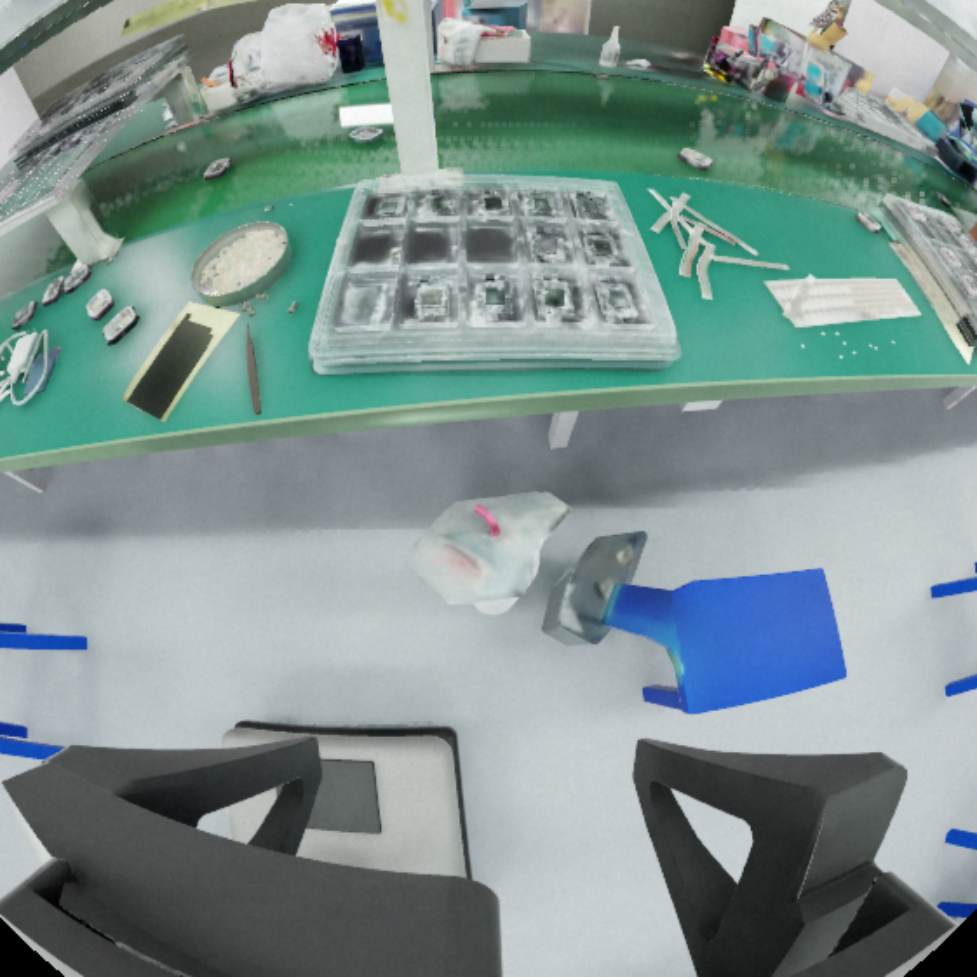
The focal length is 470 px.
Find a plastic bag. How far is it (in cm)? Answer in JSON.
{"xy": [481, 556], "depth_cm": 57.3}
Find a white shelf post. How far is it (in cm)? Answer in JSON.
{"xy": [411, 60], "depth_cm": 33.6}
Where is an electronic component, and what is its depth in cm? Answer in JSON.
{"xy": [617, 309], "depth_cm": 35.7}
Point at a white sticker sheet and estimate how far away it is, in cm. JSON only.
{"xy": [800, 300], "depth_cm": 41.6}
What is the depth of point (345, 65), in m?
0.674
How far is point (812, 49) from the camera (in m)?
0.623
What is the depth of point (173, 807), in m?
0.046
